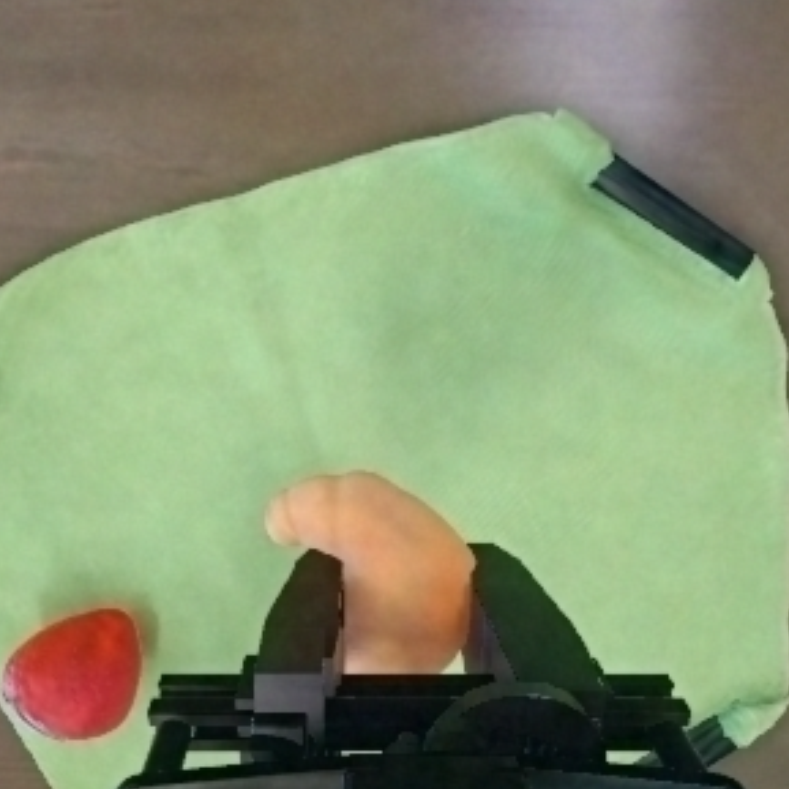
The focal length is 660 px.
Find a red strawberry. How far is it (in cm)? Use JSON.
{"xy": [55, 664], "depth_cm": 21.5}
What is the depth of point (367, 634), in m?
0.145
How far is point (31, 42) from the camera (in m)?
0.177
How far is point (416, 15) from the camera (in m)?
0.174
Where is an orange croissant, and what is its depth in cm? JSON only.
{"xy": [389, 528], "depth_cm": 14.0}
